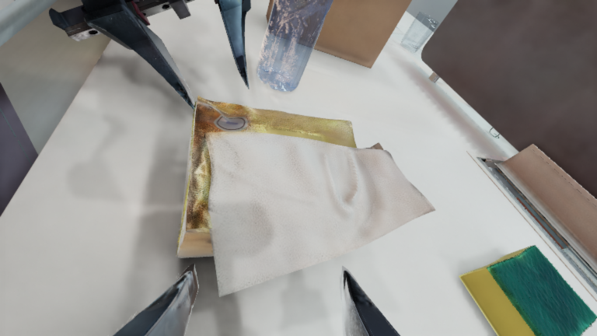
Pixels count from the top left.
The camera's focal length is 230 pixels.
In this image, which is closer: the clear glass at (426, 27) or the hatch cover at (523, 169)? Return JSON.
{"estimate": "hatch cover"}
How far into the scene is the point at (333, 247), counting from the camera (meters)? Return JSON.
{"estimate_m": 0.130}
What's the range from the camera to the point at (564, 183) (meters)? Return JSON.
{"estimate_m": 0.377}
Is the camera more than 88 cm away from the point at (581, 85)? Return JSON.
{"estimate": false}
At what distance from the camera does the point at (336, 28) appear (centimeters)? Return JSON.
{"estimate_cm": 43.2}
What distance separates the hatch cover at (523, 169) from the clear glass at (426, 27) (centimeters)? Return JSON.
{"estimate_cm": 54.7}
